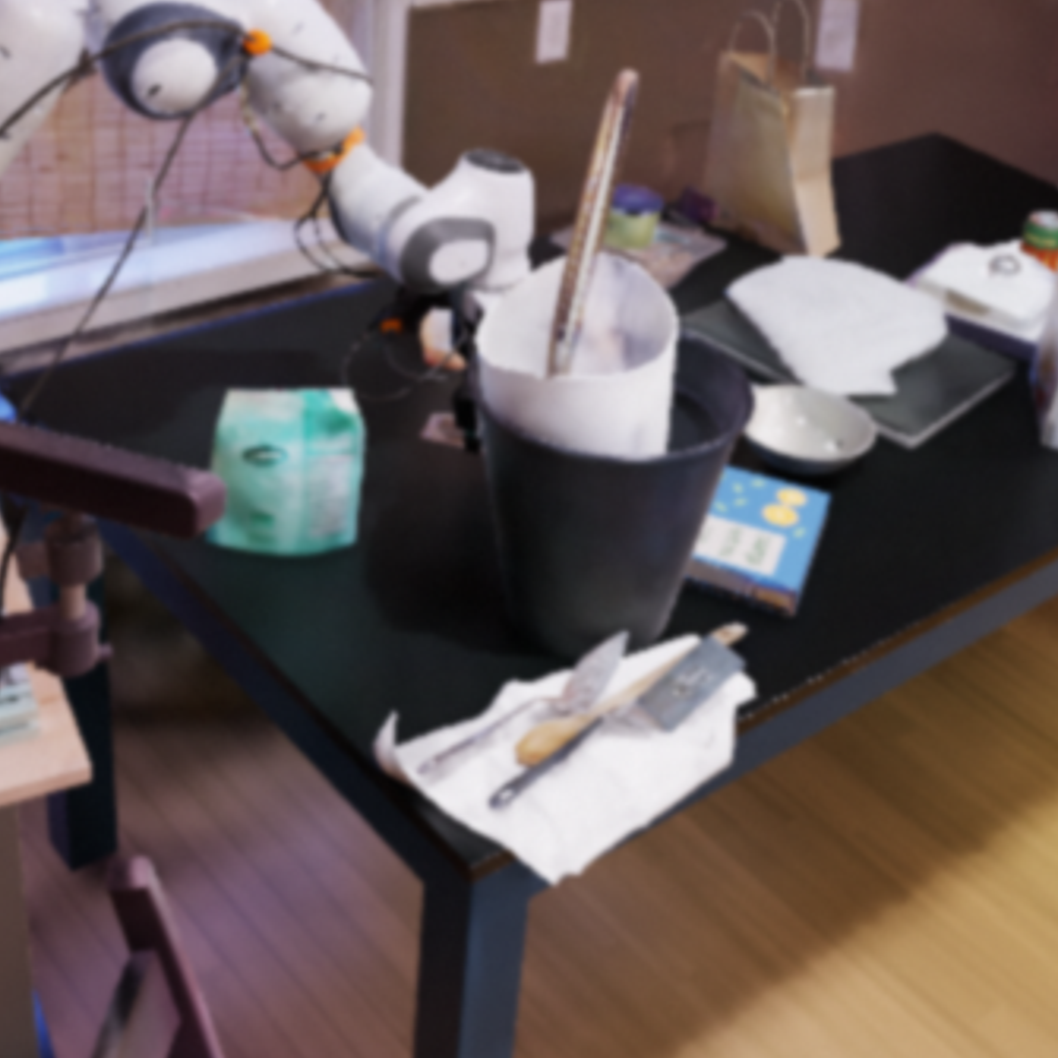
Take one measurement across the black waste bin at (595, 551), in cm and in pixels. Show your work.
Actual size ≈ 22.1 cm
Opposite edges: (493, 512), (719, 484)
Size in pixels = √((719 − 493)² + (512 − 484)²) = 228 px
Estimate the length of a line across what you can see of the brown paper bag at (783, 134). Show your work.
Actual size ≈ 18.5 cm
Opposite edges: (710, 138), (829, 133)
Size in pixels = √((829 − 710)² + (138 − 133)²) = 119 px
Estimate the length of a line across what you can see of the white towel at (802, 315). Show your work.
Actual size ≈ 29.6 cm
Opposite edges: (726, 290), (924, 356)
Size in pixels = √((924 − 726)² + (356 − 290)²) = 209 px
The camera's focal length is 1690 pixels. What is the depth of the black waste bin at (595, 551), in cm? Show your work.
Distance from the camera = focal length × actual size ÷ size in pixels = 1690 × 22.1 ÷ 228 = 163.8 cm
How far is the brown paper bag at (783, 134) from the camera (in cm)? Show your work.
Distance from the camera = focal length × actual size ÷ size in pixels = 1690 × 18.5 ÷ 119 = 262.7 cm
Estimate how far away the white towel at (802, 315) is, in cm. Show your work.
Distance from the camera = focal length × actual size ÷ size in pixels = 1690 × 29.6 ÷ 209 = 239.3 cm
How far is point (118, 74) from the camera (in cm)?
139.5
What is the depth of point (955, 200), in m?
2.835
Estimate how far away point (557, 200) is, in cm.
334.2
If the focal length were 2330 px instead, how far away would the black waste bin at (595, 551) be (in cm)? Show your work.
Distance from the camera = focal length × actual size ÷ size in pixels = 2330 × 22.1 ÷ 228 = 225.8 cm
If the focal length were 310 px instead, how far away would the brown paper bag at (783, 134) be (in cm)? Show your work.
Distance from the camera = focal length × actual size ÷ size in pixels = 310 × 18.5 ÷ 119 = 48.2 cm
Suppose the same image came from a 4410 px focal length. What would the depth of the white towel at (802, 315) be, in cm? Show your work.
Distance from the camera = focal length × actual size ÷ size in pixels = 4410 × 29.6 ÷ 209 = 624.6 cm
